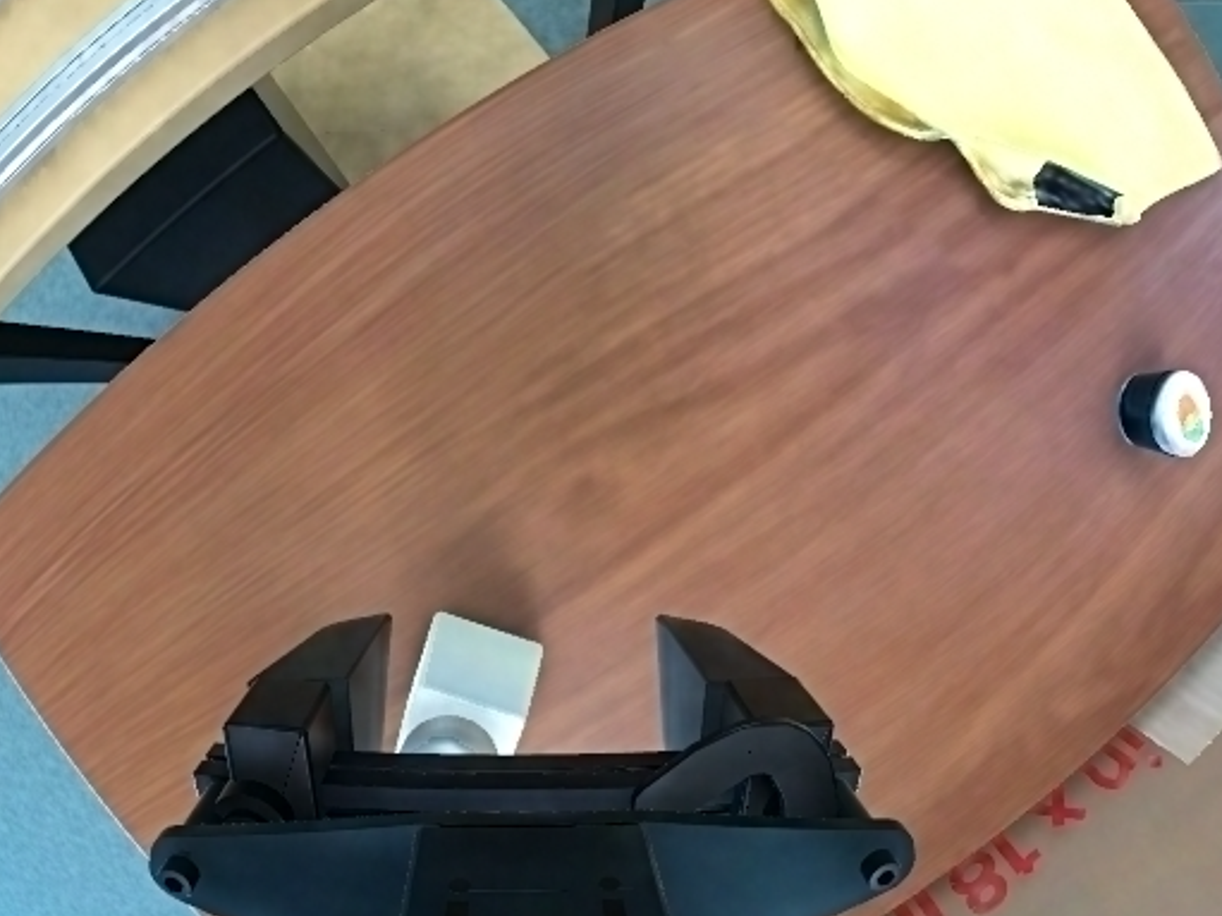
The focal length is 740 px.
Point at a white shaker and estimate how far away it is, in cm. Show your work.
Location: (489, 697)
Endpoints: (414, 680), (528, 714)
Apparent size = sqrt((528 - 414)^2 + (714 - 680)^2) = 119 px
Real size ≈ 3.0 cm
Depth = focal length * real size / apparent size = 740 * 3.0 / 119 = 18.7 cm
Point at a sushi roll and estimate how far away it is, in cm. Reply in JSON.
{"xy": [1172, 395], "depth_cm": 18.4}
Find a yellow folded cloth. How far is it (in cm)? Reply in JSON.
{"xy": [972, 68], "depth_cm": 18.2}
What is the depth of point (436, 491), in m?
0.231
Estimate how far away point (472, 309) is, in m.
0.221
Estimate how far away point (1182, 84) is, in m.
0.179
